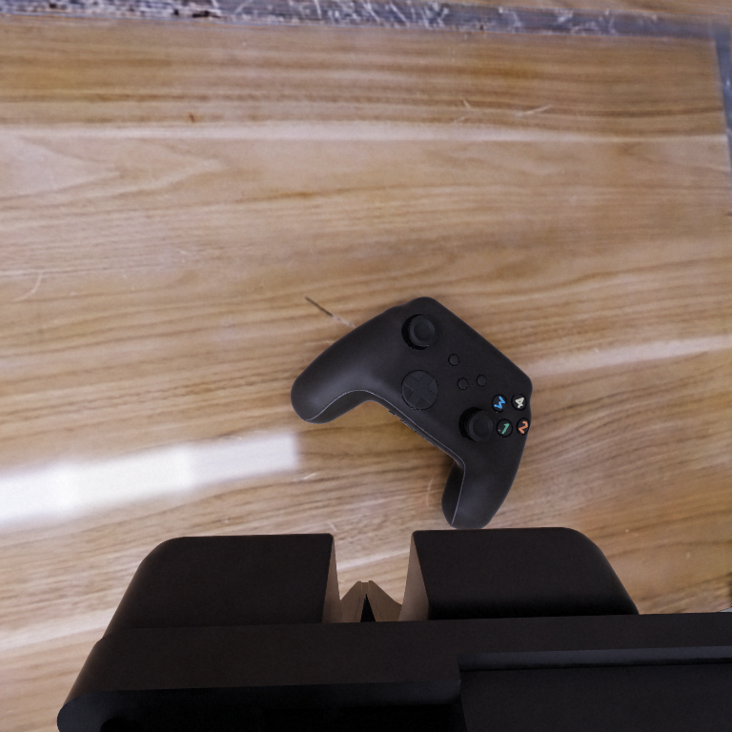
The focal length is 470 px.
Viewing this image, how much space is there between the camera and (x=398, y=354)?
0.889ft

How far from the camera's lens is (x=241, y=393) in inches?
11.43

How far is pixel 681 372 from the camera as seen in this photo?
38.0cm

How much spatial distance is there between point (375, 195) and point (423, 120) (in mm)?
67

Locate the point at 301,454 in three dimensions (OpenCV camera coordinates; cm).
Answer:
(-4.1, 5.7, 29.9)

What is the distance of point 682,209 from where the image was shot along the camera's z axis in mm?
385

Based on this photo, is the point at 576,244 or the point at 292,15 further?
the point at 576,244

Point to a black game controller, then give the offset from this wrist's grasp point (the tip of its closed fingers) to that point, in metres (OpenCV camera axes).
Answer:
[462, 393], offset (0.059, -0.058, 0.127)

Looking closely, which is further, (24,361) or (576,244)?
(576,244)

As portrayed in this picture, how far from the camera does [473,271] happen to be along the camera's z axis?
0.334 m

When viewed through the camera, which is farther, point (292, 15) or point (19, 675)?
point (292, 15)

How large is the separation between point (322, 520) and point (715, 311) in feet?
1.194

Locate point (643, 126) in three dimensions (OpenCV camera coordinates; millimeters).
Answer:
(225, -194, 377)

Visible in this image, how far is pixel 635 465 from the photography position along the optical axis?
1.199 ft

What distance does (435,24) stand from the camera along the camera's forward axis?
332mm

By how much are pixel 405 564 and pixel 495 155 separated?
0.975 feet

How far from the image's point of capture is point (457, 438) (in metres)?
0.276

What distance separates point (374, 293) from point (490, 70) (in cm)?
19.1
